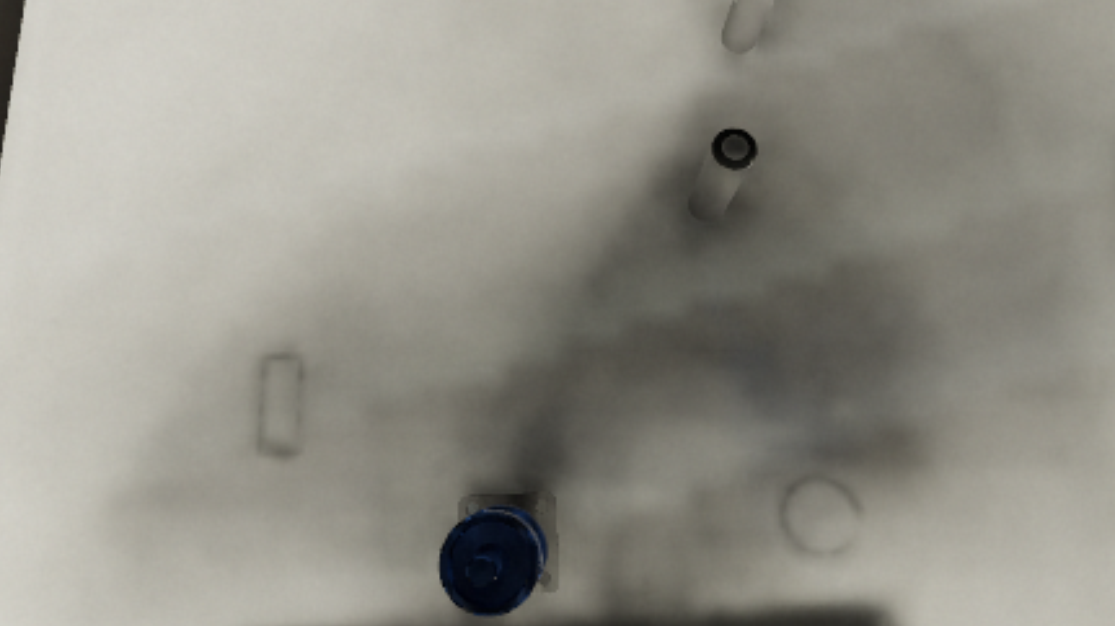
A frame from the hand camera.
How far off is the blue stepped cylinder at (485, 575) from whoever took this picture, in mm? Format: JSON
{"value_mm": 67}
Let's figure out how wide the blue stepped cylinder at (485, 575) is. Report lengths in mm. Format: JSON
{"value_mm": 14}
